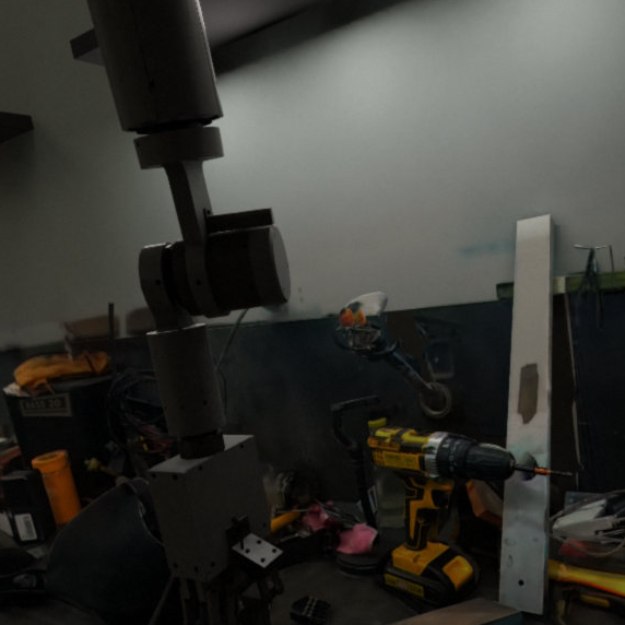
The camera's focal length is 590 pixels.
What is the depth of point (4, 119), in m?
1.13
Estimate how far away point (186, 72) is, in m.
0.38
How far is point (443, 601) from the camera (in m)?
0.69
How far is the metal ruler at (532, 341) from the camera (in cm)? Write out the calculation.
Physical size ≈ 4.7 cm
Edges: (511, 341), (551, 342)
Size in the image = √((551 − 511)² + (342 − 341)²) = 40 px
Depth = focal length × physical size / size in the image = 590 × 4.7 / 40 = 69.3 cm
